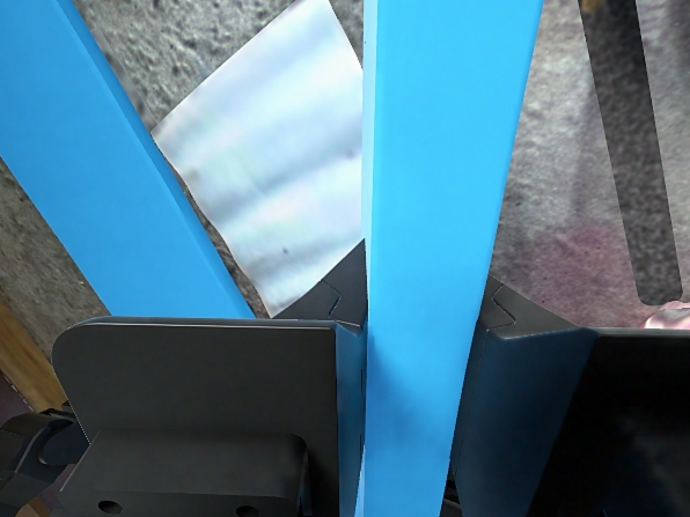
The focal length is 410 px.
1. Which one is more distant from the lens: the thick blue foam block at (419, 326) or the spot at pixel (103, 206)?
spot at pixel (103, 206)
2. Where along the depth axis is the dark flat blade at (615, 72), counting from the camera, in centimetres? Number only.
21.6
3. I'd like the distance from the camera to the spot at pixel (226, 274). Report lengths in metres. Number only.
0.389
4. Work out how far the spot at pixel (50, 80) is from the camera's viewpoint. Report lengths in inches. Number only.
13.6
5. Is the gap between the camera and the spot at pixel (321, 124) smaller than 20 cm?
No
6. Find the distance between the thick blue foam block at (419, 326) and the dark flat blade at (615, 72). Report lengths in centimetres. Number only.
22.8
